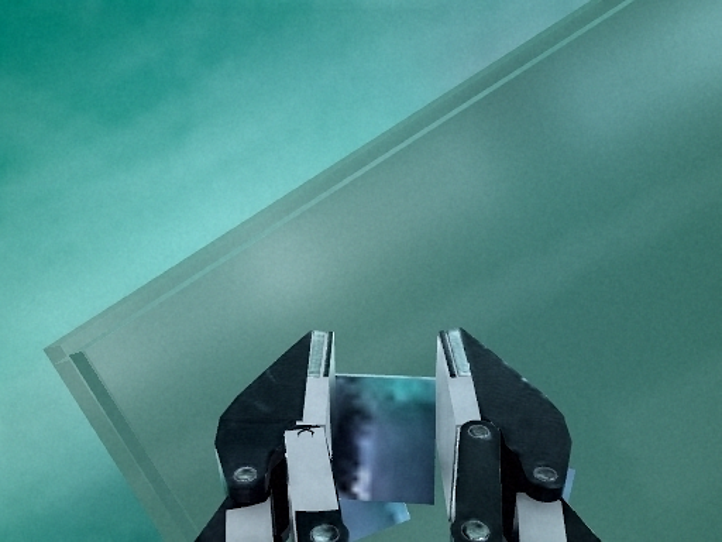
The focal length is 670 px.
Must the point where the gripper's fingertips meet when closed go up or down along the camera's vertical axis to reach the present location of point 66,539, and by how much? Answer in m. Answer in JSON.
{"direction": "down", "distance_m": 0.062}

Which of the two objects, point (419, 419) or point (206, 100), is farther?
point (206, 100)

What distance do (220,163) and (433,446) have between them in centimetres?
11.8

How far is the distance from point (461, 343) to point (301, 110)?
10.6cm

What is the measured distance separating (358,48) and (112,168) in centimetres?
9.3

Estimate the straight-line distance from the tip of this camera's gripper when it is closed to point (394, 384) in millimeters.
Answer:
3

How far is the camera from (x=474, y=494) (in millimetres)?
120

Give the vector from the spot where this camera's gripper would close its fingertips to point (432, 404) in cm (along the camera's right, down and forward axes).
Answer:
(1.3, 0.7, 0.0)

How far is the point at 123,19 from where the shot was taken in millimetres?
228

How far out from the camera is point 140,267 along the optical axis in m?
0.228

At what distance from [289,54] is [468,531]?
0.170 m

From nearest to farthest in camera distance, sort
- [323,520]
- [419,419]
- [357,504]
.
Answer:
[323,520]
[419,419]
[357,504]

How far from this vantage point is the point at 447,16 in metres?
0.228

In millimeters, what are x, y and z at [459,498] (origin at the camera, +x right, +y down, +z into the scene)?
(17, 40, 119)

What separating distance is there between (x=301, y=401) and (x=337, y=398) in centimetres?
3.6

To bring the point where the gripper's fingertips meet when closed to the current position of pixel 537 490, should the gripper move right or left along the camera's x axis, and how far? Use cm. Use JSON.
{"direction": "right", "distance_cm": 2.6}

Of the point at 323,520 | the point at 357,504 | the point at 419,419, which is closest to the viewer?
the point at 323,520

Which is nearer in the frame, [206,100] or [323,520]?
[323,520]

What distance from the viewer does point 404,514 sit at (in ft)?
0.720

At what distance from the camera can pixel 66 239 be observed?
0.747 feet

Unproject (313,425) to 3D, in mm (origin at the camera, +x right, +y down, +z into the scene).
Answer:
(-10, 32, 138)

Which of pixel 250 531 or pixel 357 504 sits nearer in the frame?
pixel 250 531

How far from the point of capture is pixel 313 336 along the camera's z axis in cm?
16.9

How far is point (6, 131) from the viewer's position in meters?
0.228

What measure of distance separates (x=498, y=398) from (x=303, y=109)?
12.6 centimetres

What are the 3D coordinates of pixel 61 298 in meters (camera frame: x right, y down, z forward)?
(-0.101, 0.009, 0.227)

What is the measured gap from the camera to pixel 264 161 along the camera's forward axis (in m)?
0.228
